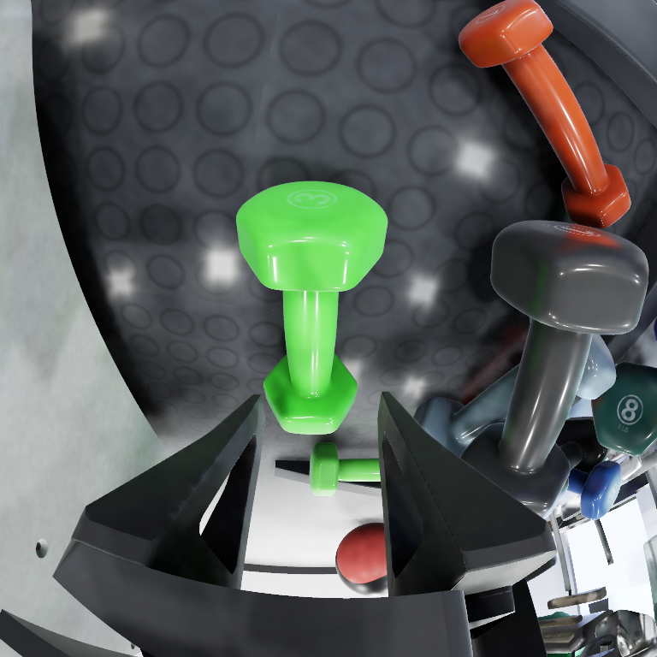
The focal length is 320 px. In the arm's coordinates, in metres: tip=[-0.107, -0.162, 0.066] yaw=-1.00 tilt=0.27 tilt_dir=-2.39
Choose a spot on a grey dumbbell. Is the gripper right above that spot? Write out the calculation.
Grey dumbbell: pixel (528, 257)
Where the gripper would land: (320, 307)
Offset right in the picture ~ 0.087 m
Offset up in the picture ~ 0.041 m
Picture right, in the arm's axes = (cos(yaw), sin(yaw)) = (cos(-1.00), sin(-1.00)) = (0.540, -0.841)
Picture up, in the arm's axes = (-sin(yaw), cos(yaw)) = (0.841, 0.540)
Move = offset right * picture right + offset up * picture up = 0.087 * (0.540, -0.841) + 0.041 * (0.841, 0.540) = (0.081, -0.051) m
Target = tip + move = (-0.107, -0.162) + (0.081, -0.051) = (-0.026, -0.213) m
Length of the move = sqrt(0.081**2 + (-0.051)**2) = 0.096 m
Lined up (within 0.02 m)? 0.096 >= 0.02, so no
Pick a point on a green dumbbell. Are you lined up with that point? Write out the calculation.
Green dumbbell: pixel (323, 236)
Where the gripper would land: (320, 307)
Offset right in the picture ~ 0.001 m
Offset up in the picture ~ 0.047 m
Picture right, in the arm's axes = (cos(yaw), sin(yaw)) = (cos(-1.00), sin(-1.00)) = (0.540, -0.841)
Picture up, in the arm's axes = (-sin(yaw), cos(yaw)) = (0.841, 0.540)
Move = offset right * picture right + offset up * picture up = 0.001 * (0.540, -0.841) + 0.047 * (0.841, 0.540) = (0.040, 0.025) m
Target = tip + move = (-0.107, -0.162) + (0.040, 0.025) = (-0.067, -0.137) m
Length of the move = sqrt(0.040**2 + 0.025**2) = 0.047 m
Lined up (within 0.02 m)? 0.047 >= 0.02, so no
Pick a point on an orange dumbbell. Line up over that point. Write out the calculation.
Orange dumbbell: pixel (576, 145)
Where the gripper would land: (320, 307)
Offset right in the picture ~ 0.116 m
Offset up in the picture ~ 0.090 m
Picture right, in the arm's axes = (cos(yaw), sin(yaw)) = (cos(-1.00), sin(-1.00)) = (0.540, -0.841)
Picture up, in the arm's axes = (-sin(yaw), cos(yaw)) = (0.841, 0.540)
Move = offset right * picture right + offset up * picture up = 0.116 * (0.540, -0.841) + 0.090 * (0.841, 0.540) = (0.138, -0.049) m
Target = tip + move = (-0.107, -0.162) + (0.138, -0.049) = (0.031, -0.211) m
Length of the move = sqrt(0.138**2 + (-0.049)**2) = 0.146 m
Lined up already (within 0.02 m)? 0.146 >= 0.02, so no
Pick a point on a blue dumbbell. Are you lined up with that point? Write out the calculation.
Blue dumbbell: pixel (591, 492)
Where the gripper would land: (320, 307)
Offset right in the picture ~ 0.302 m
Offset up in the picture ~ -0.205 m
Picture right, in the arm's axes = (cos(yaw), sin(yaw)) = (cos(-1.00), sin(-1.00)) = (0.540, -0.841)
Picture up, in the arm's axes = (-sin(yaw), cos(yaw)) = (0.841, 0.540)
Move = offset right * picture right + offset up * picture up = 0.302 * (0.540, -0.841) + (-0.205) * (0.841, 0.540) = (-0.009, -0.365) m
Target = tip + move = (-0.107, -0.162) + (-0.009, -0.365) = (-0.116, -0.527) m
Length of the move = sqrt((-0.009)**2 + (-0.365)**2) = 0.365 m
Lined up (within 0.02 m)? 0.365 >= 0.02, so no
